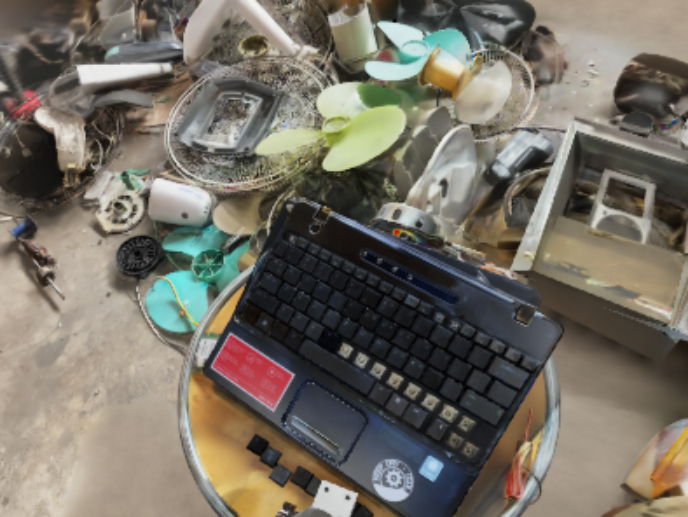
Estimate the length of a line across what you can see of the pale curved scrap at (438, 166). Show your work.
Real span ≈ 16.3 cm
Endpoints: (401, 148), (473, 183)
Apparent span = √((473 - 401)² + (183 - 148)²) = 80 px
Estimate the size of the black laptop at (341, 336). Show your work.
Real span ≈ 27.4 cm
Endpoints: (251, 282), (502, 433)
Apparent span = √((502 - 251)² + (433 - 282)²) = 293 px
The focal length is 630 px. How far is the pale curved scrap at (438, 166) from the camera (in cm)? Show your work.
Depth = focal length · real span / apparent span = 630 · 16.3 / 80 = 128.4 cm
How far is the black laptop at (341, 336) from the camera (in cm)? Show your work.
Depth = focal length · real span / apparent span = 630 · 27.4 / 293 = 58.9 cm
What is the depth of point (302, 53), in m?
1.760
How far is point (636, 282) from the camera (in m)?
1.076
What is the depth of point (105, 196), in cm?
162.7
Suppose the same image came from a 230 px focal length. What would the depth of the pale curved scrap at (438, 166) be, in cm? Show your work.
Depth = focal length · real span / apparent span = 230 · 16.3 / 80 = 46.9 cm
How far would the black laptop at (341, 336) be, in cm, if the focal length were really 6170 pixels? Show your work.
Depth = focal length · real span / apparent span = 6170 · 27.4 / 293 = 577.0 cm
